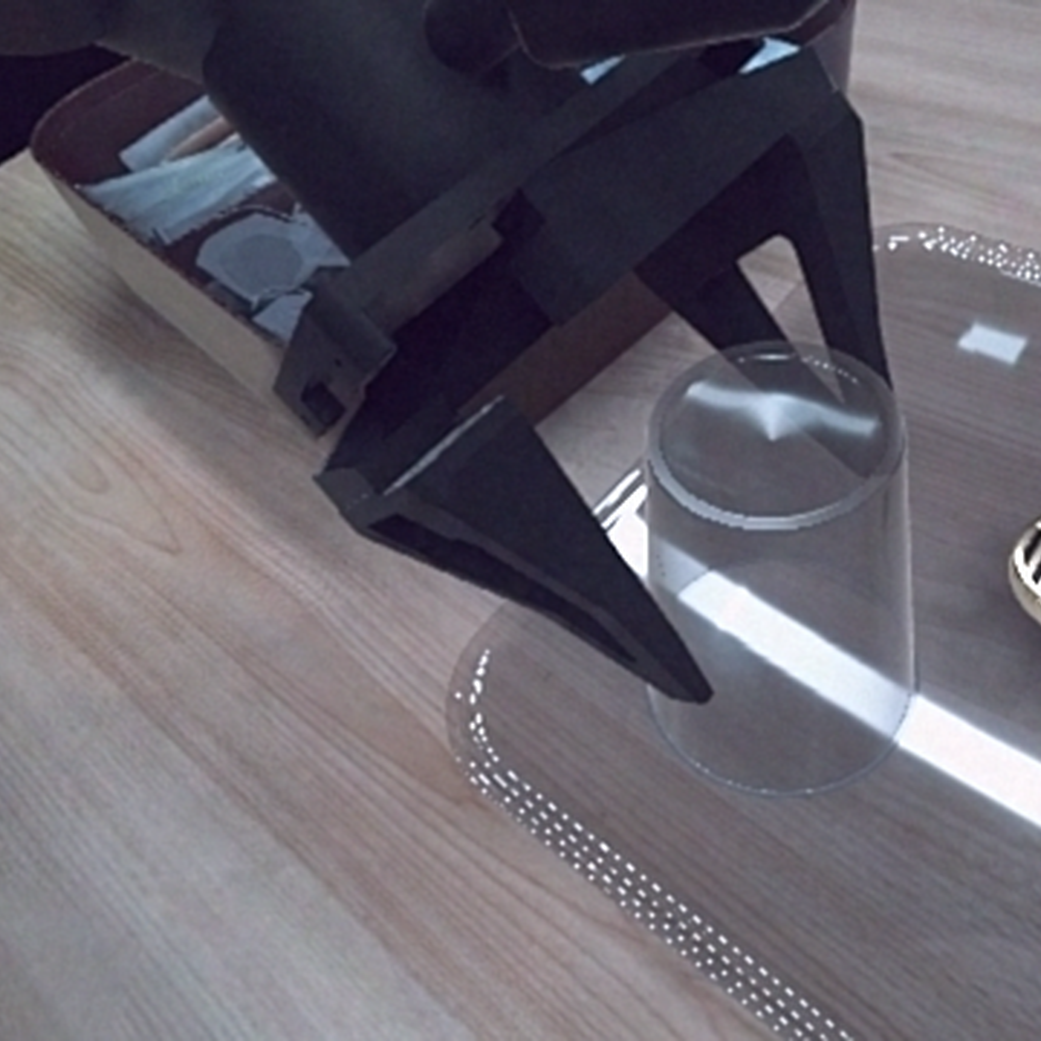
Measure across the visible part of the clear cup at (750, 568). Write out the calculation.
True size: about 5.3 cm
Edge pixels: (645, 572), (910, 564)
Size in the image = sqrt((910 - 645)^2 + (572 - 564)^2) = 265 px
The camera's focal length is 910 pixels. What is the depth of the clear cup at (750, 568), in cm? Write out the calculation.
Depth = focal length * true size / size in the image = 910 * 5.3 / 265 = 18.2 cm
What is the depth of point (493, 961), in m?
0.212
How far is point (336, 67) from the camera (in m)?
0.146
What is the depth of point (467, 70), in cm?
14.7
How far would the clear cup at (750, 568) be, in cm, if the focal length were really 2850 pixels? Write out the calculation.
Depth = focal length * true size / size in the image = 2850 * 5.3 / 265 = 57.0 cm
